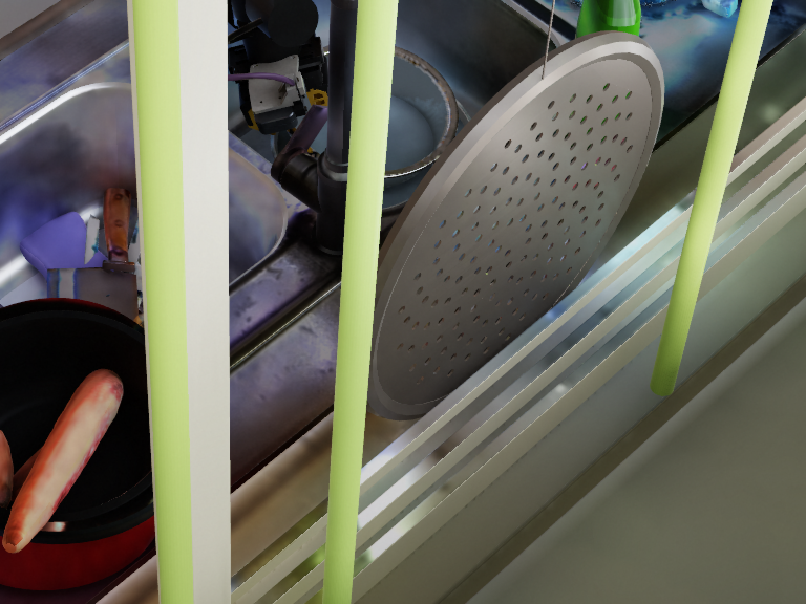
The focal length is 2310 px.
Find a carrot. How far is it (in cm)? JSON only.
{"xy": [79, 435], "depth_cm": 200.0}
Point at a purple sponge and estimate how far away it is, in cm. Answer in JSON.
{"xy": [64, 249], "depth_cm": 245.1}
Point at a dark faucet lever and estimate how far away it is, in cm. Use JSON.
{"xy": [309, 123], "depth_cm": 225.7}
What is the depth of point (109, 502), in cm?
196.5
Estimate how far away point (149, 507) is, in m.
1.970
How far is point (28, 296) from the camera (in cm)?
244.0
